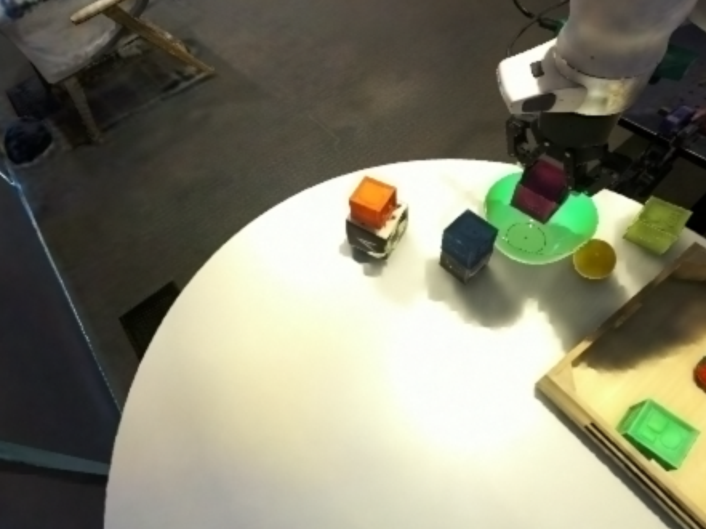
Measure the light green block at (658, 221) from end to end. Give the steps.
Real span ≈ 7.3 cm
Edges: (644, 248), (669, 203)
Apparent span = √((669 − 644)² + (248 − 203)²) = 51 px
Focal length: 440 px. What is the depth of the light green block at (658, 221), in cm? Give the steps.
Depth = focal length × real span ÷ apparent span = 440 × 7.3 ÷ 51 = 63.0 cm
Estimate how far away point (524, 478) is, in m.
0.551
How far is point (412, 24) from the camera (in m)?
2.265
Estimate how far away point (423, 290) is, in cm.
70.8
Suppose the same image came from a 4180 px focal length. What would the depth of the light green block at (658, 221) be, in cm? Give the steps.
Depth = focal length × real span ÷ apparent span = 4180 × 7.3 ÷ 51 = 598.3 cm
